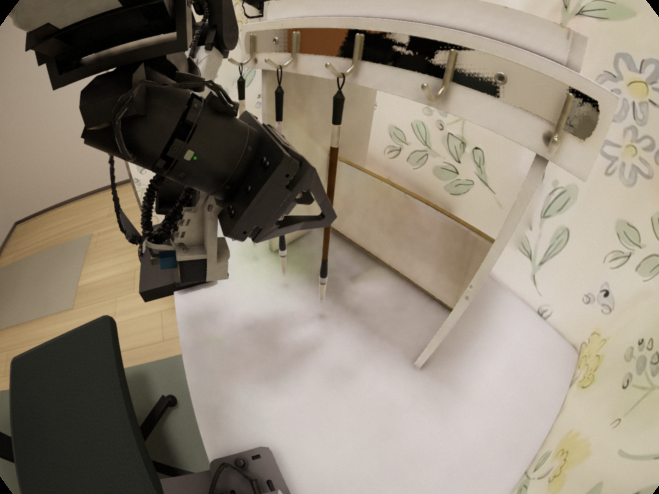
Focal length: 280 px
### Find the distance between the brown calligraphy brush seen at column 333, row 161 and the camera. [cm] A rough figure will do.
23 centimetres

### Estimate the distance from the camera to the spot at pixel column 389, row 31. [cm] A rough figure will do.
16 centimetres

### depth from camera for the spot at pixel column 174, row 347
[cm] A rough figure will do.
104 centimetres

### How far off is the spot at pixel column 389, row 31 from the spot at pixel column 398, row 70, in cm? A rough figure will do.
3 centimetres

### How much further away from here is the spot at pixel column 321, row 426 than the spot at pixel column 398, row 70, in cm? A rough figure will do.
10 centimetres

### How much distance separates the camera from the spot at pixel column 176, row 331, in cm? A rough figure will do.
111 centimetres

### Figure out whether the spot at pixel column 134, row 313 or the spot at pixel column 217, row 0 is nearer the camera.
the spot at pixel column 217, row 0

